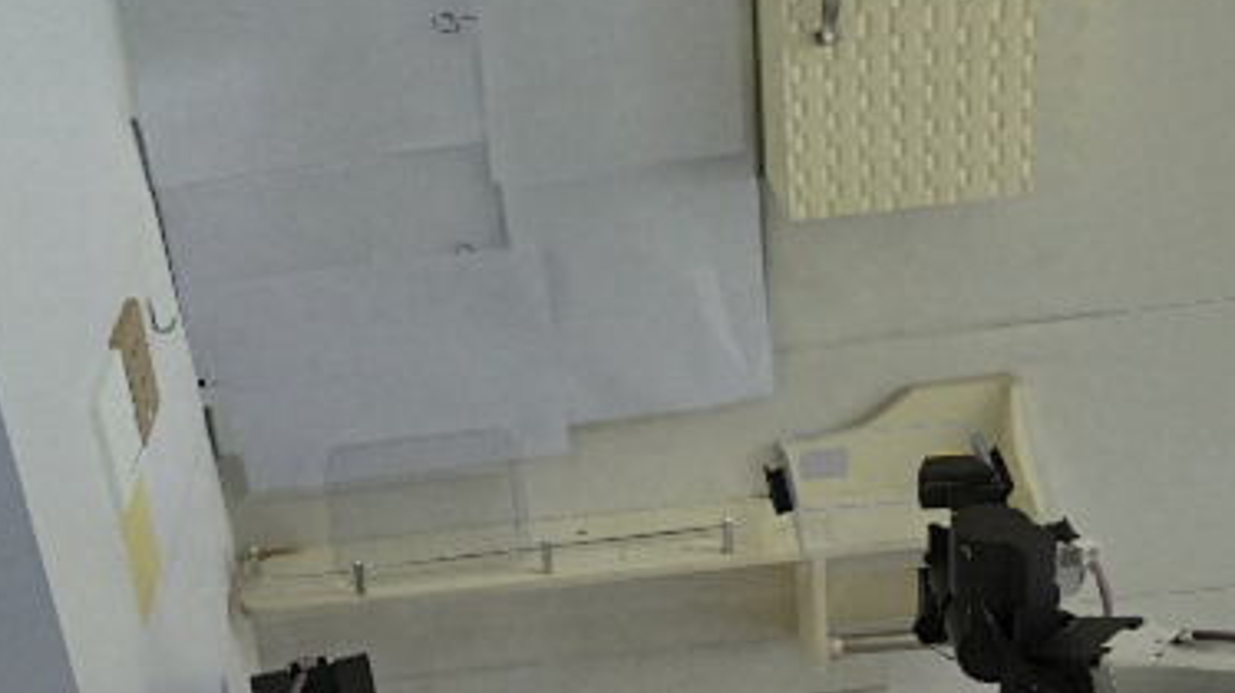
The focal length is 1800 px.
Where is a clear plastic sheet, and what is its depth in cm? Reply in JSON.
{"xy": [391, 490], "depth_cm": 160.1}
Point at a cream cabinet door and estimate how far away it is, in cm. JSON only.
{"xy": [899, 8], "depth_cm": 133.4}
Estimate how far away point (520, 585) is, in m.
1.583
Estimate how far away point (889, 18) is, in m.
1.337
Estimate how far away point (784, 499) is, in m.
1.535
